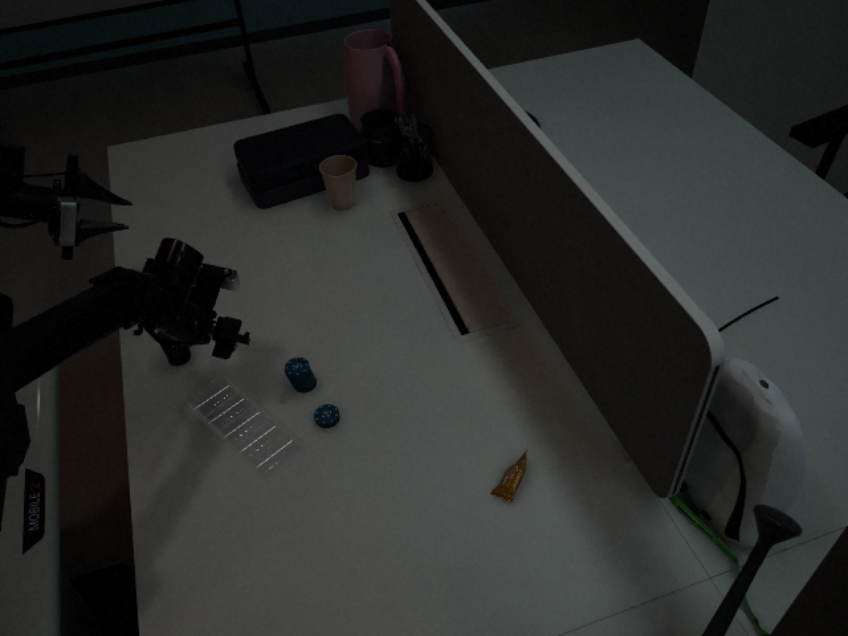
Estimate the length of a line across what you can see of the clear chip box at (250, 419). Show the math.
Physical span ≈ 7.9 cm
Edges: (227, 445), (263, 406)
Span in the image = √((263 − 227)² + (445 − 406)²) = 53 px
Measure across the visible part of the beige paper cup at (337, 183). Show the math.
Physical span ≈ 11.3 cm
Edges: (337, 155), (337, 210)
Span in the image = 210 − 155 = 55 px
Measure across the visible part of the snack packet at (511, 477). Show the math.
Physical span ≈ 7.3 cm
Edges: (501, 498), (523, 453)
Span in the image = √((523 − 501)² + (498 − 453)²) = 50 px
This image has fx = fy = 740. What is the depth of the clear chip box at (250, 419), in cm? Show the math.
Depth = focal length × physical span ÷ span in the image = 740 × 7.9 ÷ 53 = 110.3 cm
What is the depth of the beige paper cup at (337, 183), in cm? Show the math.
Depth = focal length × physical span ÷ span in the image = 740 × 11.3 ÷ 55 = 152.0 cm
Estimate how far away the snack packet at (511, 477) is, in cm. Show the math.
Depth = focal length × physical span ÷ span in the image = 740 × 7.3 ÷ 50 = 108.0 cm
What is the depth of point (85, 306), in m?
0.832
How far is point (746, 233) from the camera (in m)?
1.426
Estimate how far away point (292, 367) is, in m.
1.160
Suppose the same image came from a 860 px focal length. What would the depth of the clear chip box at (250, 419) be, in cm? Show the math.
Depth = focal length × physical span ÷ span in the image = 860 × 7.9 ÷ 53 = 128.2 cm
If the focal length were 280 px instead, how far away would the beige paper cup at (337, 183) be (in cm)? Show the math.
Depth = focal length × physical span ÷ span in the image = 280 × 11.3 ÷ 55 = 57.5 cm
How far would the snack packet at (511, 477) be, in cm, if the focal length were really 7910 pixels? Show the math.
Depth = focal length × physical span ÷ span in the image = 7910 × 7.3 ÷ 50 = 1154.9 cm
